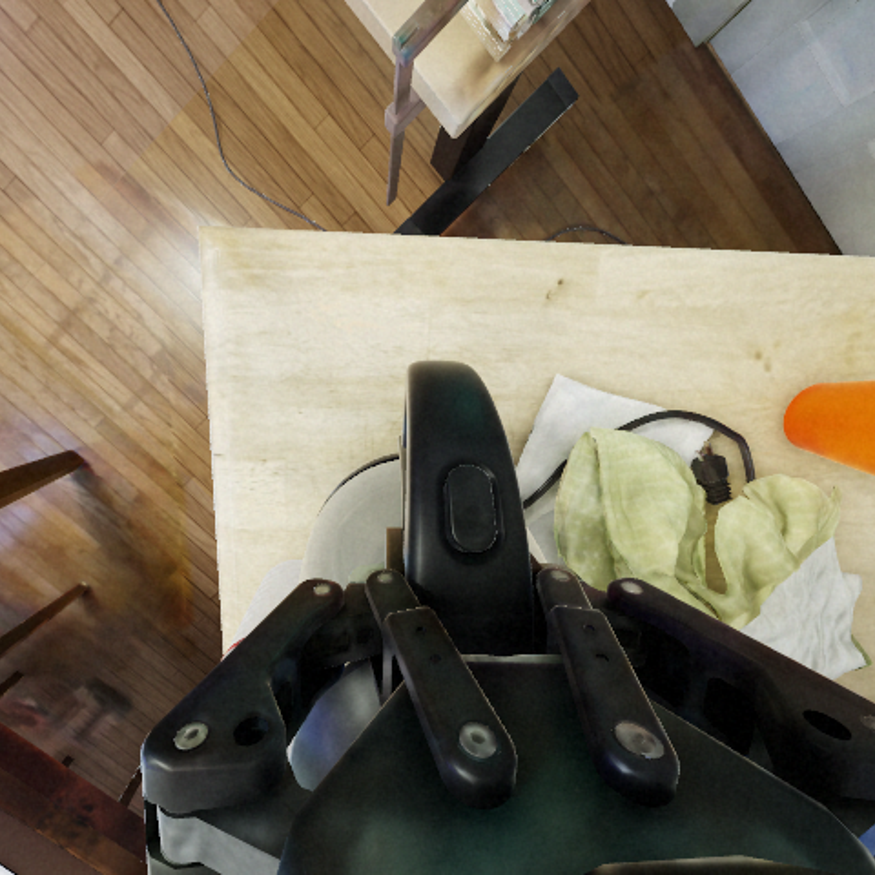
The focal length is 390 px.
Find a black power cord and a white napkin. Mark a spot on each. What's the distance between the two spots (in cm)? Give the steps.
Black power cord: at (713, 480), depth ≈ 31.7 cm
White napkin: at (558, 407), depth ≈ 29.4 cm
Difference across the image ≈ 14.6 cm
Depth difference = 31.7 - 29.4 = 2.3 cm
Straight-line distance = √(difference across the image² + depth difference²) = √(14.6² + 2.3²) = 14.8 cm
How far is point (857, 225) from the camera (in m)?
1.089
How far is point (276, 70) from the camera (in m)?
1.049
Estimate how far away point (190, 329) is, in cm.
117.2
